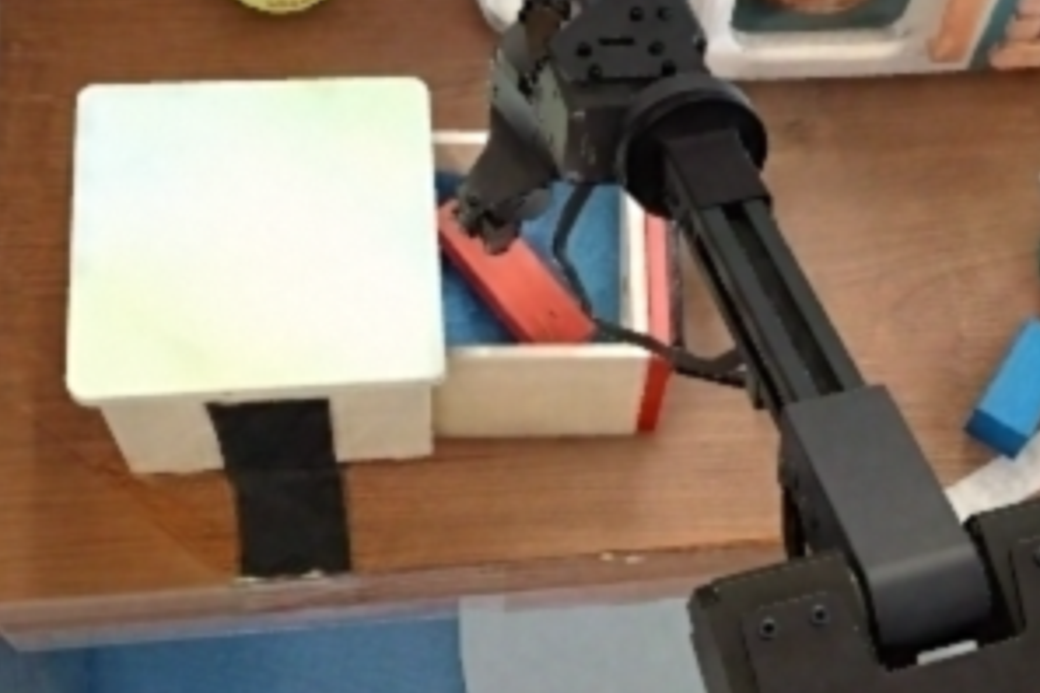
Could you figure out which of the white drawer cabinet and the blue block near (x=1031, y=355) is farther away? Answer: The blue block
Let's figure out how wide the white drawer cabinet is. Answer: Around 0.149 m
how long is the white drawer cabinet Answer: Around 0.217 m
